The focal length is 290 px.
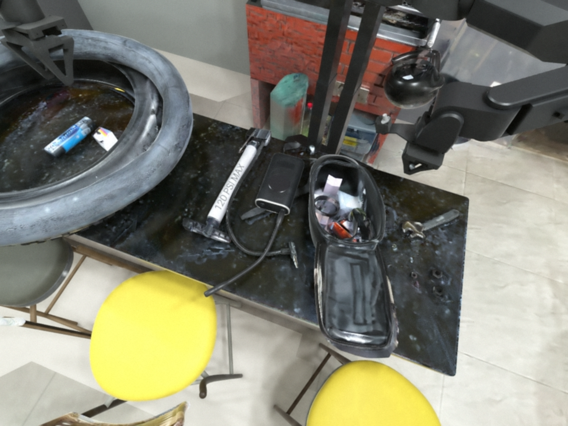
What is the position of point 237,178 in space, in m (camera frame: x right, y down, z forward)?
(-0.105, -0.077, 0.655)

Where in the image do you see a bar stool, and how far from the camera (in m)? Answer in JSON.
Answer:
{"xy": [30, 287], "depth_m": 0.854}

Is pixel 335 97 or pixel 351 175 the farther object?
pixel 335 97

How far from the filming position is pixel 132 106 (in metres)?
0.788

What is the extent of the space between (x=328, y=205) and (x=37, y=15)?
0.606 meters

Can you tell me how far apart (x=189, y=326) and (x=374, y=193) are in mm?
618

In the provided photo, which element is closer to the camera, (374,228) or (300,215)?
(374,228)

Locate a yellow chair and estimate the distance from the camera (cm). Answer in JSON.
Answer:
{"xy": [376, 405], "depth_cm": 75.9}

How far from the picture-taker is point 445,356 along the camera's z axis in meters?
0.548

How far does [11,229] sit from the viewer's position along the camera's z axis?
0.468 meters

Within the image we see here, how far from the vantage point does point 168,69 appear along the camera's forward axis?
0.635 metres

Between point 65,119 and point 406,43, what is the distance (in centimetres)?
130.4

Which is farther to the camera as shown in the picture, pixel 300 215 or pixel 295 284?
pixel 300 215

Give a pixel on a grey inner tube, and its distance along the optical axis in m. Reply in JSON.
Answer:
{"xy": [92, 42], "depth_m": 0.666}

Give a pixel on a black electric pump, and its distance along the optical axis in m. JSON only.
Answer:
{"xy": [289, 175], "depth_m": 0.660}

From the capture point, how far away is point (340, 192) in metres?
0.679

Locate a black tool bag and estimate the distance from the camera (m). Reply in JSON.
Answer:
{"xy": [344, 285], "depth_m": 0.504}

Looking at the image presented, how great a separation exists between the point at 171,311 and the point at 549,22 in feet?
3.349

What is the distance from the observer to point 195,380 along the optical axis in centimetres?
118.9

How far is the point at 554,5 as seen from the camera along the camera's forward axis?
47.2 cm

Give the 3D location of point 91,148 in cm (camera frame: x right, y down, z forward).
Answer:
(-47.5, -15.8, 72.2)

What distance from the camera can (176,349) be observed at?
792mm
